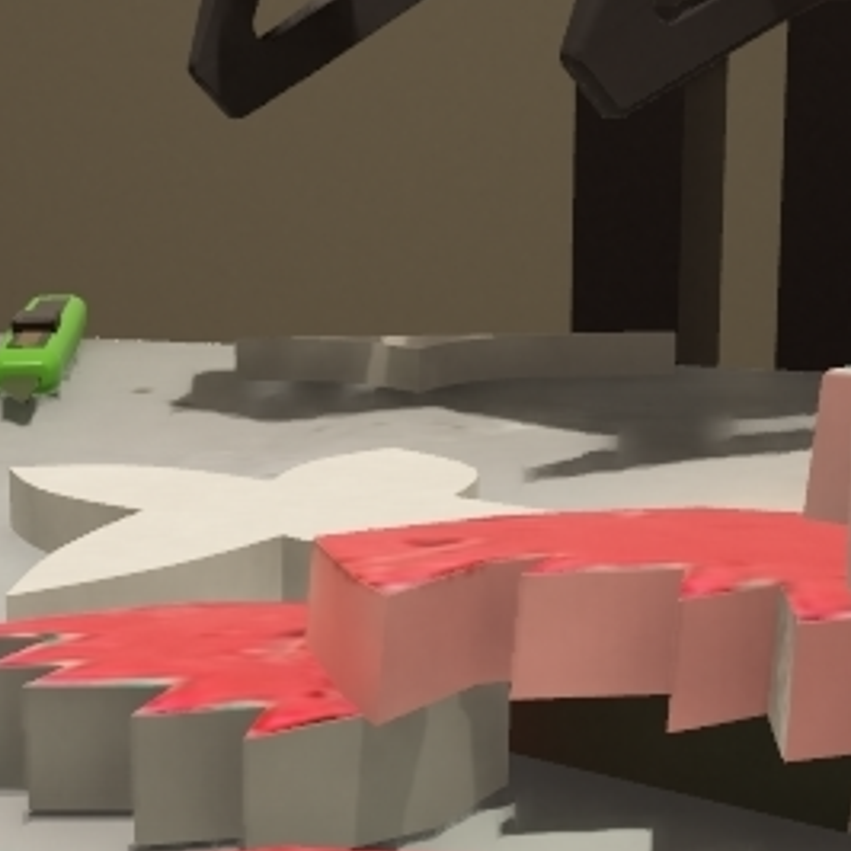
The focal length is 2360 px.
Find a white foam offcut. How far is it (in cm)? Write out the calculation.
Position in the image: (452, 353)
Endpoints: (236, 366), (674, 359)
Apparent size = √((674 − 236)² + (366 − 359)²) = 438 px
Physical size ≈ 9.3 cm
Distance = focal length × physical size ÷ apparent size = 2360 × 9.3 ÷ 438 = 50.1 cm
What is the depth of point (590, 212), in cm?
107.9
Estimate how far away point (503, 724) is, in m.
0.22
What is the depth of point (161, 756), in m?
0.20
